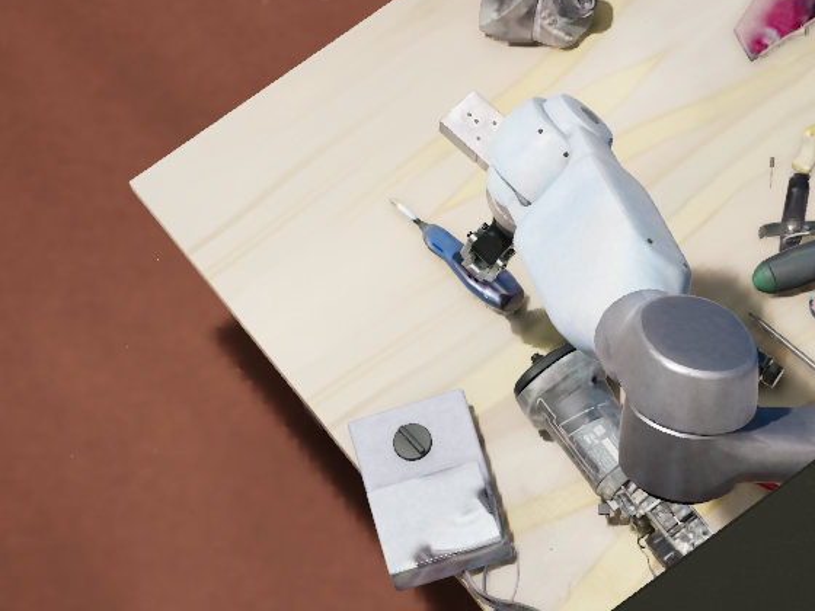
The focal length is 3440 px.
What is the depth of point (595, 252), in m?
2.501
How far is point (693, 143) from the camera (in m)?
3.104
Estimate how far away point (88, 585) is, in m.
3.514
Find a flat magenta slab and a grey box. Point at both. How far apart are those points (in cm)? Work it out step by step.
Flat magenta slab: pixel (758, 28), depth ≈ 313.7 cm
Grey box: pixel (432, 470), depth ≈ 294.3 cm
Offset in the image plane ≈ 48.6 cm
Depth offset = 313.7 - 294.3 = 19.4 cm
Straight-line distance = √(offset in the image plane² + depth offset²) = √(48.6² + 19.4²) = 52.3 cm
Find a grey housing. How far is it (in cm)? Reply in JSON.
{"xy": [507, 8], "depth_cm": 311.6}
